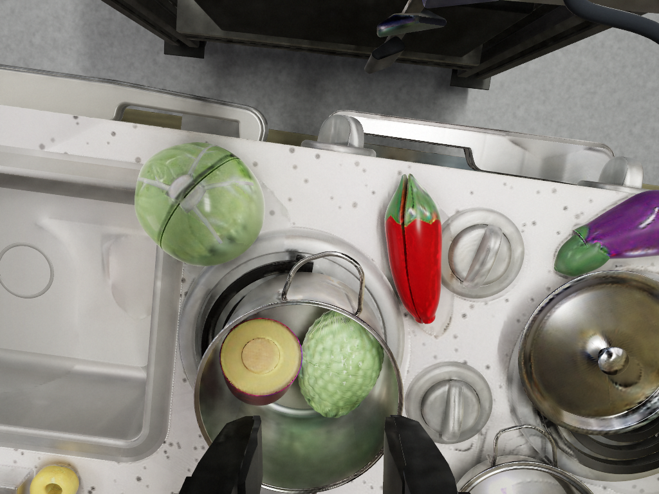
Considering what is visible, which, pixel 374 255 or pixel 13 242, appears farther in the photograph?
pixel 13 242

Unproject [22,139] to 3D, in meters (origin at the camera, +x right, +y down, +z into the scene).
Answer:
(-0.171, -0.060, 0.286)

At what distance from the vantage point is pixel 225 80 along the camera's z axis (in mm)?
796

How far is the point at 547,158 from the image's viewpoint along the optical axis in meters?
0.41

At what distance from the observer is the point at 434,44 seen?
54.5 cm

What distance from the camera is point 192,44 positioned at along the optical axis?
681mm

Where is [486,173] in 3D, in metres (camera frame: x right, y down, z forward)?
(0.089, -0.041, 0.292)

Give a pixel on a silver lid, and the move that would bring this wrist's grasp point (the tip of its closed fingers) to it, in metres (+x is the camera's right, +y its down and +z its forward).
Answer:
[601,342], offset (0.154, -0.019, 0.098)

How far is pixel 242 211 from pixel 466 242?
0.416ft

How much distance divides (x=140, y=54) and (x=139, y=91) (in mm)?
439

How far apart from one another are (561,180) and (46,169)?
0.37 metres

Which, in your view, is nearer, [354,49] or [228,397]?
[228,397]

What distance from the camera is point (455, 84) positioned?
0.71 meters

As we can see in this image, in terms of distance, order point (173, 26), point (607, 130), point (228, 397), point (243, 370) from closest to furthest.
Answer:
point (243, 370)
point (228, 397)
point (173, 26)
point (607, 130)

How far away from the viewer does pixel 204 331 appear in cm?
29.0

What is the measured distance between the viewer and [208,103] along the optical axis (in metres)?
0.41

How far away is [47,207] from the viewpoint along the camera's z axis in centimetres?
35.7

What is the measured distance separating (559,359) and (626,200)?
0.10 m

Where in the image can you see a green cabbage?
(215, 210)

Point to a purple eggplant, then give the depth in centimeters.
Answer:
(623,235), 28.3 centimeters
